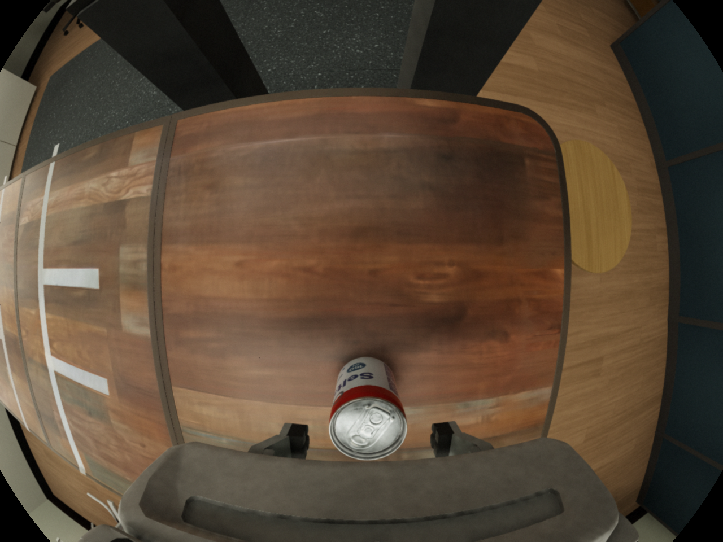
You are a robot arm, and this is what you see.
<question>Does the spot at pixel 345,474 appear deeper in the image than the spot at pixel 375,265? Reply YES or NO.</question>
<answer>NO</answer>
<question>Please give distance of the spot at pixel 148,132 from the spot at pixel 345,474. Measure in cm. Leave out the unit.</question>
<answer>39.2</answer>
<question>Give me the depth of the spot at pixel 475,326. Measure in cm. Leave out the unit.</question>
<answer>25.6</answer>
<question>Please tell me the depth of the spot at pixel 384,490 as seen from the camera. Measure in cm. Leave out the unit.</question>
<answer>8.8</answer>
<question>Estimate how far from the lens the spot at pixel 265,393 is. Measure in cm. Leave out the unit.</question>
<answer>25.6</answer>
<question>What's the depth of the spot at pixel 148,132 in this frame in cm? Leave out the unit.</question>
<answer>25.1</answer>
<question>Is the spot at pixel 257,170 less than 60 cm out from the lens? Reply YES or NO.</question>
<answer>YES</answer>
